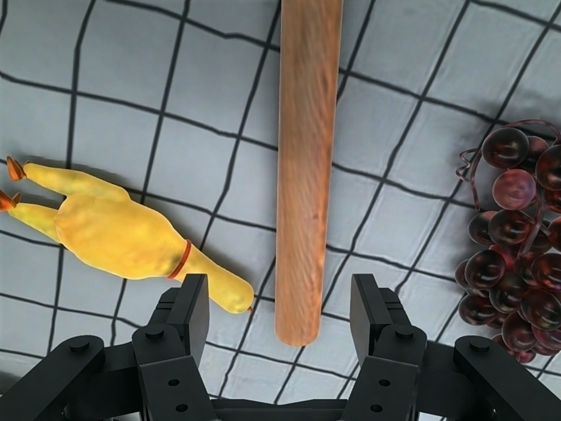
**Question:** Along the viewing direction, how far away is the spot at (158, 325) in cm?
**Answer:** 14.8 centimetres

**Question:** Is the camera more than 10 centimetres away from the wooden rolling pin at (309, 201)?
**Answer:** yes

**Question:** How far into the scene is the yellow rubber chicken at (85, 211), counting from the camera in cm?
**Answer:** 26.2 centimetres

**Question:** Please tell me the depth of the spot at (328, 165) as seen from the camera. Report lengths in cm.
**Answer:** 25.2 centimetres

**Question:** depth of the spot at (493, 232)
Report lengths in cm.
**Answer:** 26.8 centimetres

